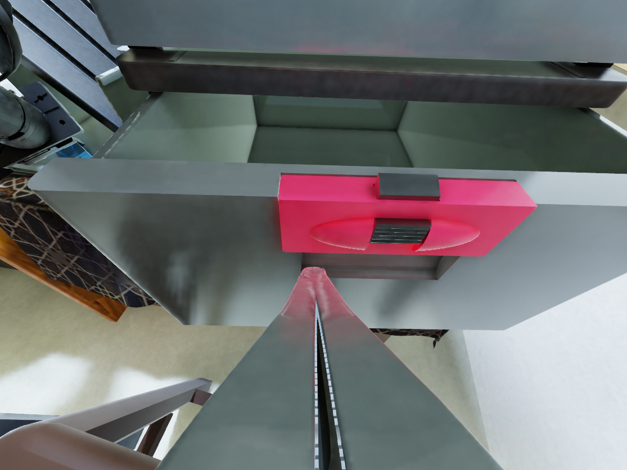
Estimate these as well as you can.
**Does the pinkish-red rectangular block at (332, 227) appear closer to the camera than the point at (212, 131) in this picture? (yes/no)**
Yes

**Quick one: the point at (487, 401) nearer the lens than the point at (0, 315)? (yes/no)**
Yes

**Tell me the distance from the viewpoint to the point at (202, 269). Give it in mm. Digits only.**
132

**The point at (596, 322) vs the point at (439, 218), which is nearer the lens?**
point at (439, 218)

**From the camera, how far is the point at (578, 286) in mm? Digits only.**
153

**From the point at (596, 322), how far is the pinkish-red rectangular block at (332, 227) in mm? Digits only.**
488

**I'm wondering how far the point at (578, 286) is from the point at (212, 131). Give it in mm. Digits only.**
302

